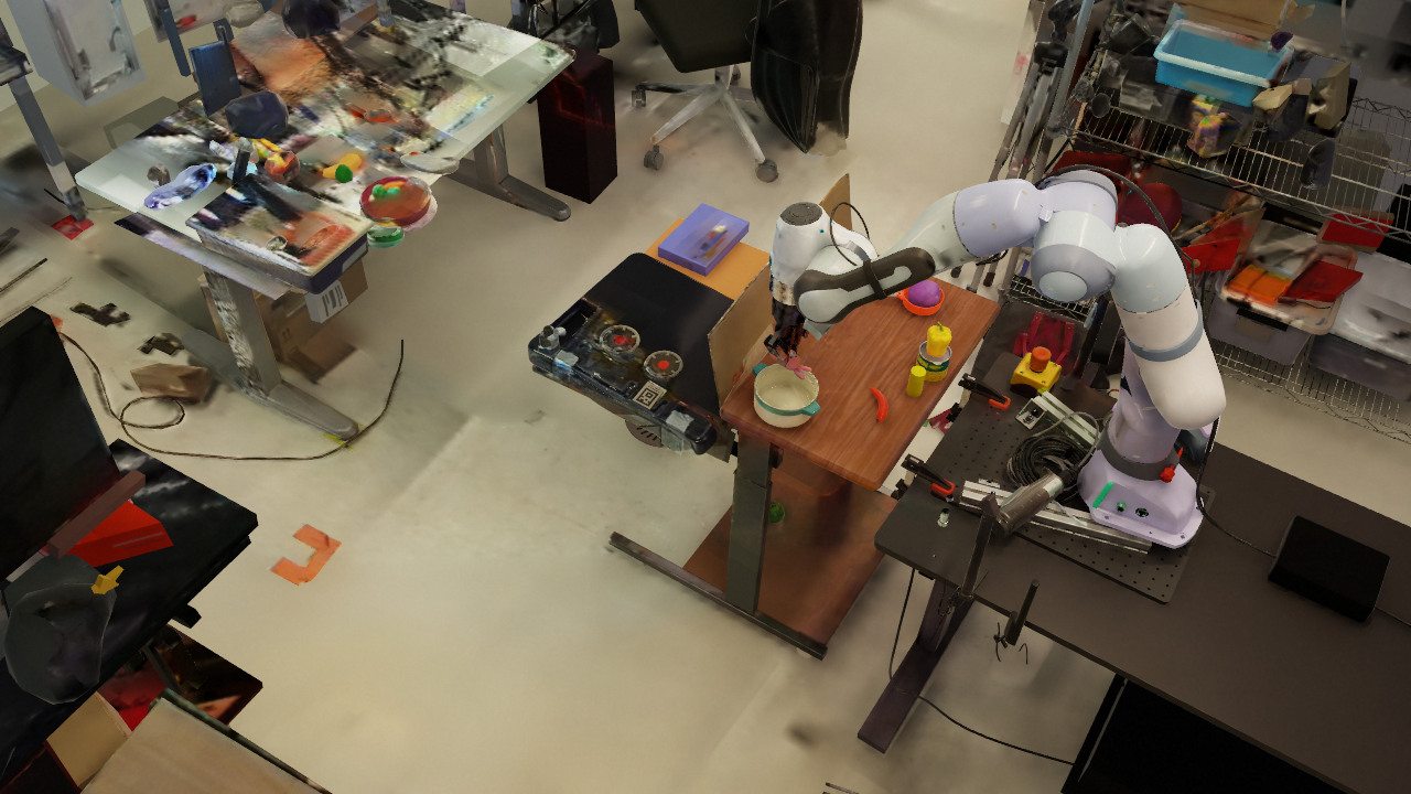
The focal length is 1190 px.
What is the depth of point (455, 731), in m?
2.685
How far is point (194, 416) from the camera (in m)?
3.303
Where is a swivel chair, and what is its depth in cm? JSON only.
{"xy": [814, 42], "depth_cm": 365.7}
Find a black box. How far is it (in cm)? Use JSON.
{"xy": [1331, 583], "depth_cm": 208.7}
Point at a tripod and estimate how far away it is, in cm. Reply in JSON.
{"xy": [1054, 63], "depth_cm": 306.8}
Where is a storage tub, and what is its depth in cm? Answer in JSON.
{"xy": [1289, 345], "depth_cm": 327.9}
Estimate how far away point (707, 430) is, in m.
2.443
